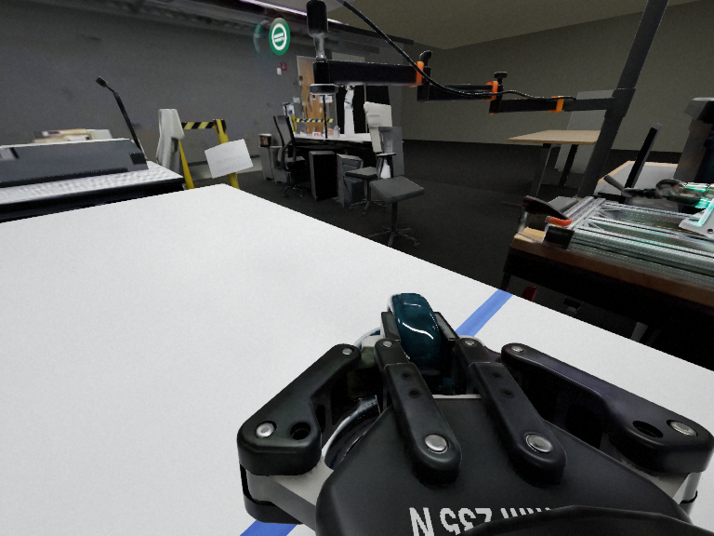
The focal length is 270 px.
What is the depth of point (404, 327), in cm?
14.7
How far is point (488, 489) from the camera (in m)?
0.063
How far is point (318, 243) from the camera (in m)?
0.642
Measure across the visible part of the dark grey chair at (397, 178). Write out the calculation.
Physical span: about 96.4 cm
Endpoints: (393, 237), (401, 127)
Span in pixels = sqrt((401 - 393)^2 + (237 - 127)^2) = 110 px
